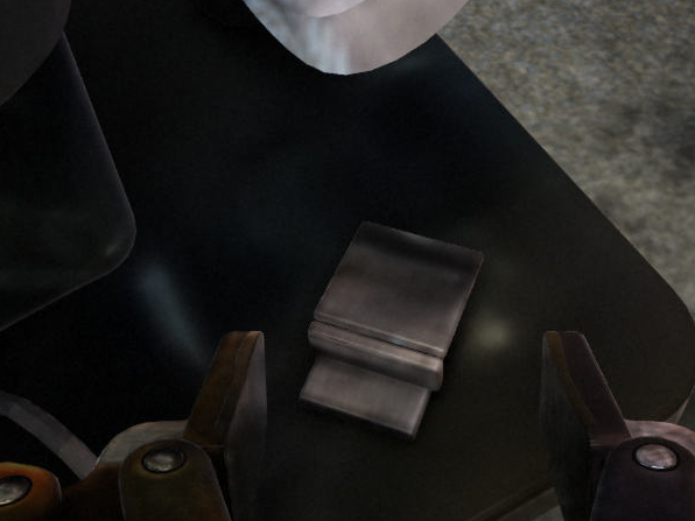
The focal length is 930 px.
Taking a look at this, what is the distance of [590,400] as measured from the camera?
14.0 centimetres

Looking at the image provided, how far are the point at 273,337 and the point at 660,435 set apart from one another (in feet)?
0.374

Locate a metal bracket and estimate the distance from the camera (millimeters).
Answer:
(388, 297), 217 millimeters

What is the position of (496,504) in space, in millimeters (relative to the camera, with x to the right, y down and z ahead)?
(32, 52, 202)

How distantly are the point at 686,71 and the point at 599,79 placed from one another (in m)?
0.130

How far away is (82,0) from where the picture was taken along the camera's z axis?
1.024 ft

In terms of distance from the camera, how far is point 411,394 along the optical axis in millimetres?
213

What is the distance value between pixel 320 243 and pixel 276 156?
0.034 meters

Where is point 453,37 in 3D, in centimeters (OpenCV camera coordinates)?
(16.4, -34.5, 141.4)

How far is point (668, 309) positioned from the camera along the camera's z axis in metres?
0.227

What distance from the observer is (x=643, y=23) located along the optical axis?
55.38 inches

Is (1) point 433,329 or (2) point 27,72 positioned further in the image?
(1) point 433,329

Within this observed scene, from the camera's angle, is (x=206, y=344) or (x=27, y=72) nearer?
(x=27, y=72)

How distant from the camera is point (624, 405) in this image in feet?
0.698

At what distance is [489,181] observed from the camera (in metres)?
0.254

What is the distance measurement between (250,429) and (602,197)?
1.122 metres

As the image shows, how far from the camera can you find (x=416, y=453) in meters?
0.210

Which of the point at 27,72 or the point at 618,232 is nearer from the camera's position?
the point at 27,72
